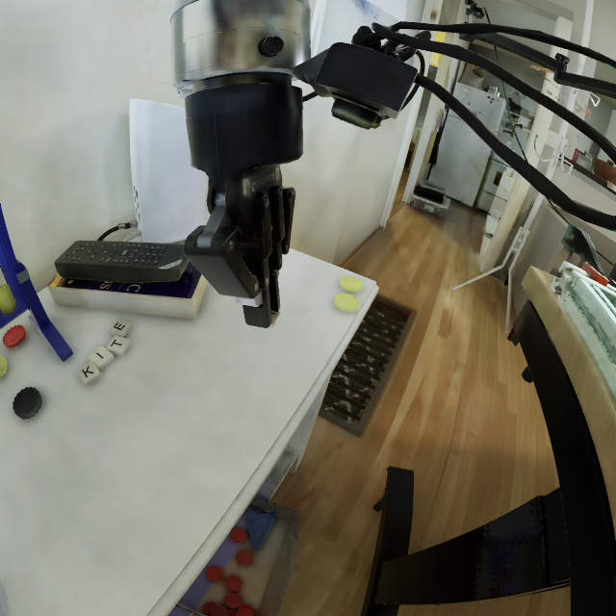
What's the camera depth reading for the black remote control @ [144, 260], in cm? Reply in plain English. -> The camera sees the black remote control @ [144, 260] at a depth of 28.0 cm.
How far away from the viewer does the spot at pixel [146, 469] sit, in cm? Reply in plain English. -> The depth of the spot at pixel [146, 469] is 17.6 cm.
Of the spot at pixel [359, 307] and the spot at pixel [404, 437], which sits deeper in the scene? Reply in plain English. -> From the camera's viewpoint, the farther of the spot at pixel [359, 307] and the spot at pixel [404, 437] is the spot at pixel [404, 437].
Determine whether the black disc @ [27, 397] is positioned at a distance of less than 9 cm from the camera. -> No.
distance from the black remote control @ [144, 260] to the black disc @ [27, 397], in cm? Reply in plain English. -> distance from the black remote control @ [144, 260] to the black disc @ [27, 397] is roughly 18.1 cm
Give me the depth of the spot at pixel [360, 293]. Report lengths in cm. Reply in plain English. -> In camera coordinates, the spot at pixel [360, 293] has a depth of 39.1 cm.
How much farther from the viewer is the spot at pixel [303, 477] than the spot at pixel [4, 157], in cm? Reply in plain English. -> Taking the spot at pixel [4, 157] as the reference, the spot at pixel [303, 477] is farther away by 55.9 cm.
